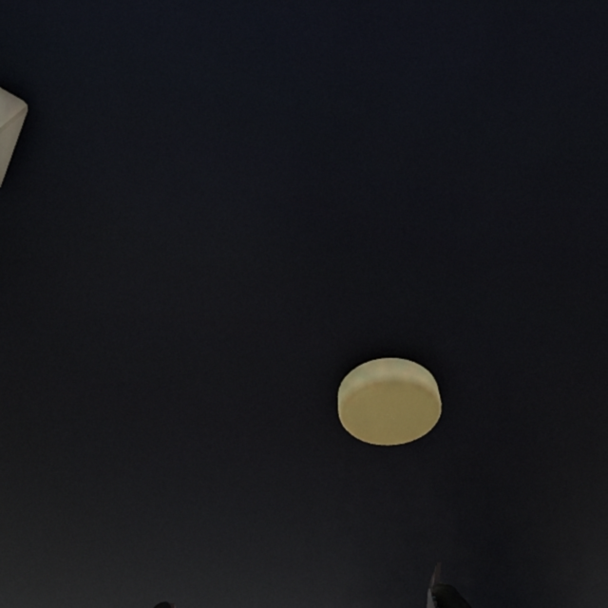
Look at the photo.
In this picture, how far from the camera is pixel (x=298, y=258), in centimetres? 12.5cm
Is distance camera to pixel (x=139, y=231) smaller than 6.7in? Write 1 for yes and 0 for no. 1
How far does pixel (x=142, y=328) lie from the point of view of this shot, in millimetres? 139mm
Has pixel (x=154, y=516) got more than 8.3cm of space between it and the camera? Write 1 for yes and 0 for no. 1
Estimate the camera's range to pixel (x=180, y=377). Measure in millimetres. 150mm
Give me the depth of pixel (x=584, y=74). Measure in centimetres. 9.9cm
